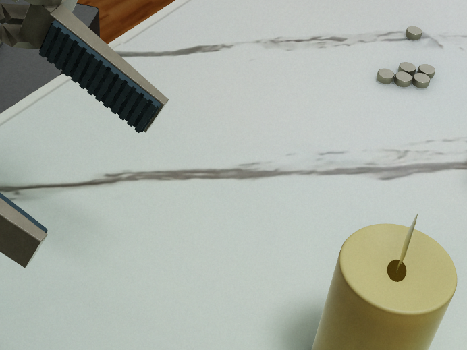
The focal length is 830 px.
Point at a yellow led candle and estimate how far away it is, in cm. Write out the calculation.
Location: (371, 275)
Edges: (330, 285), (435, 333)
Size in pixels = √((435 − 330)² + (333 − 285)²) = 115 px
True size ≈ 4.7 cm
Distance from the camera = focal length × true size ÷ size in pixels = 830 × 4.7 ÷ 115 = 33.9 cm
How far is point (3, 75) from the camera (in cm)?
121.6
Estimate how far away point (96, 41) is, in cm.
33.7
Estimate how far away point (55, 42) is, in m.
0.339
